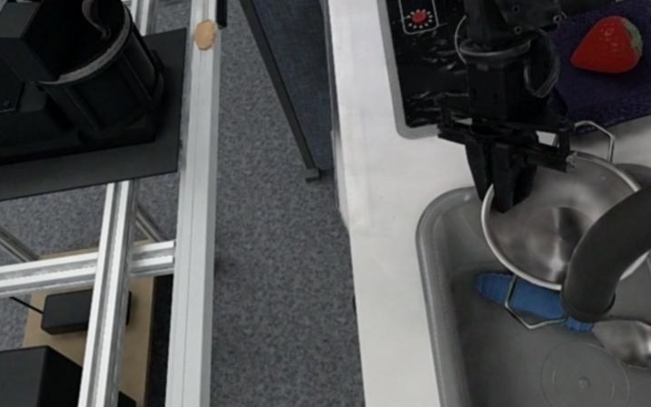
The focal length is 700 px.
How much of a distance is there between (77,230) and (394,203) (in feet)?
3.285

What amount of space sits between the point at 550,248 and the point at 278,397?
0.757m

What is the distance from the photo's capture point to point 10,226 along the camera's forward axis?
1.395 metres

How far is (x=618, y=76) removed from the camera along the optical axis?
511 mm

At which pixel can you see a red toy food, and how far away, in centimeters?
(618, 50), 48.6 centimeters

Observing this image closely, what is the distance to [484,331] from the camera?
521 millimetres

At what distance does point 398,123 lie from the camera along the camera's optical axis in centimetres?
54.5

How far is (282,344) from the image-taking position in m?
1.162

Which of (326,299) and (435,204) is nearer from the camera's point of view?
(435,204)

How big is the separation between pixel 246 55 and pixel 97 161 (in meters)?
0.965

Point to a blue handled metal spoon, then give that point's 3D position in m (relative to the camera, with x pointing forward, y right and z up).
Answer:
[638, 335], at (0.497, 0.217, -0.090)

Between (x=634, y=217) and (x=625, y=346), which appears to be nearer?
(x=634, y=217)

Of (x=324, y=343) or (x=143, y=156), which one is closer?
(x=143, y=156)

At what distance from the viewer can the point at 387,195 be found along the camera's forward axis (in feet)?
1.705

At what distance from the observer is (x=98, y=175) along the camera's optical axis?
575 millimetres

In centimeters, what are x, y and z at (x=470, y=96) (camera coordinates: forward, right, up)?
(42.8, 8.9, 6.6)

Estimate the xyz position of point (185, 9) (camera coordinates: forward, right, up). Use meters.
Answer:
(1.618, -0.332, 0.459)

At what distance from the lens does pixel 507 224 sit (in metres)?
0.459

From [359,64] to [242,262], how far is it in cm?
72.3
